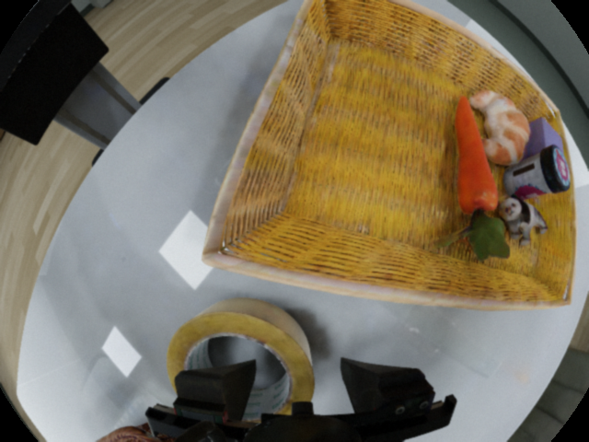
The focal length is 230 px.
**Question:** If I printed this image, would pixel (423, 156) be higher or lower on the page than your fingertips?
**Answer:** Higher.

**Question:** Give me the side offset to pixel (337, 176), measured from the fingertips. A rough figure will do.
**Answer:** 3cm to the right.

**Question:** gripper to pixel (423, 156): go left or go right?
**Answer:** Right.

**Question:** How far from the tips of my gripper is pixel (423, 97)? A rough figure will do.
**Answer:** ~30cm.

